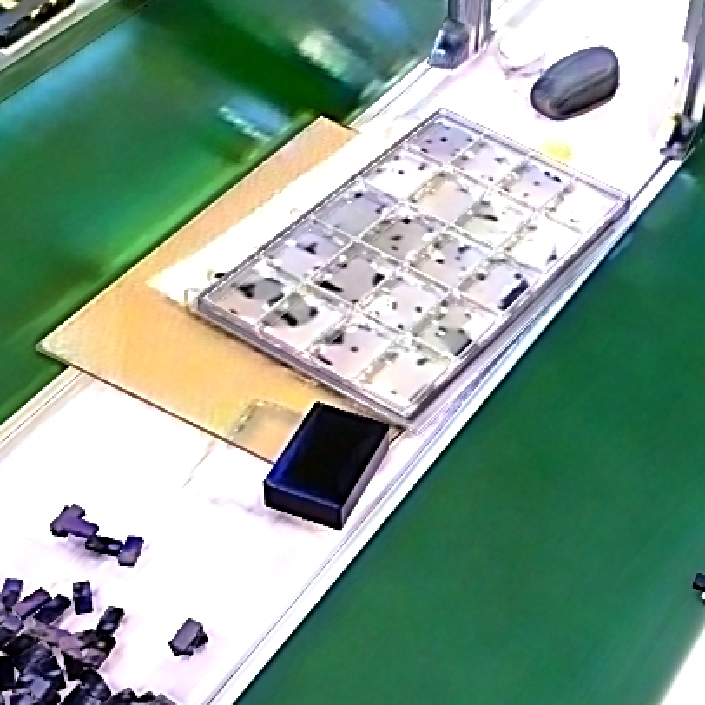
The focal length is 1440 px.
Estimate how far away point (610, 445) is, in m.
1.522
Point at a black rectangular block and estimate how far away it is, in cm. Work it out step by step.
Pixel: (316, 452)
Edge pixels: (288, 442), (366, 488)
Size in pixels = √((366 - 288)² + (488 - 442)²) = 91 px
Physical size ≈ 8.9 cm
Distance from the camera = focal length · physical size / size in pixels = 1440 · 8.9 / 91 = 140.8 cm
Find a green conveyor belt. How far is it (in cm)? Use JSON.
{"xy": [514, 634], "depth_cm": 134.8}
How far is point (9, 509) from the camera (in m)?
1.382
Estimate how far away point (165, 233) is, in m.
1.676
